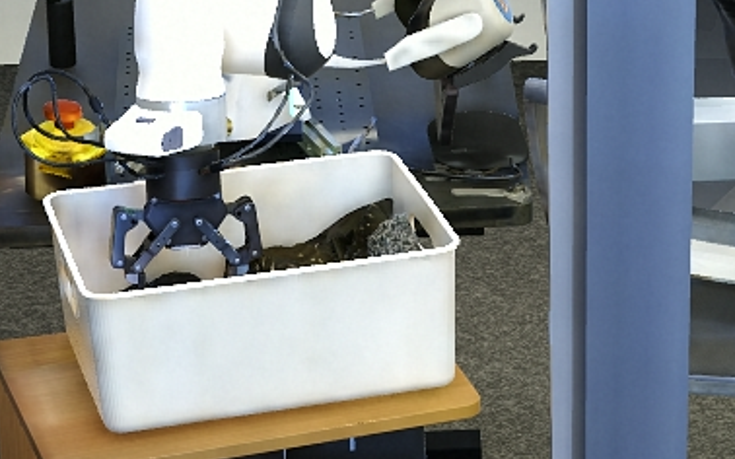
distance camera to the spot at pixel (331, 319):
319 centimetres
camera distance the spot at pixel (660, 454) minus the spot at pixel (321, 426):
-59 centimetres
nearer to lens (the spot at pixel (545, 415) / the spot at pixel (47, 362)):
The spot at pixel (47, 362)
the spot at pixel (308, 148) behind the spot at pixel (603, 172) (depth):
113 centimetres
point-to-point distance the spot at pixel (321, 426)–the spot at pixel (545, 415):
167 centimetres
